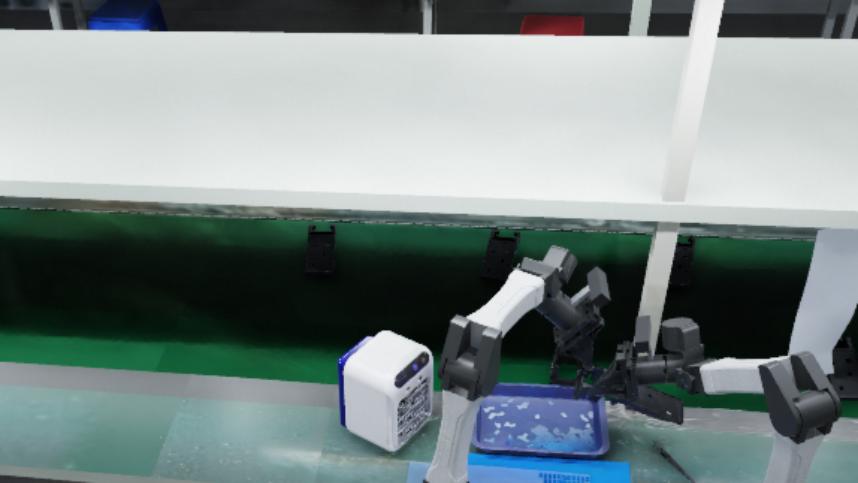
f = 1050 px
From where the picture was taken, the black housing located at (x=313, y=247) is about 2.90 m away.
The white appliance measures 0.20 m across.
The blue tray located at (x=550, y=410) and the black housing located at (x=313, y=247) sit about 0.90 m from each other.
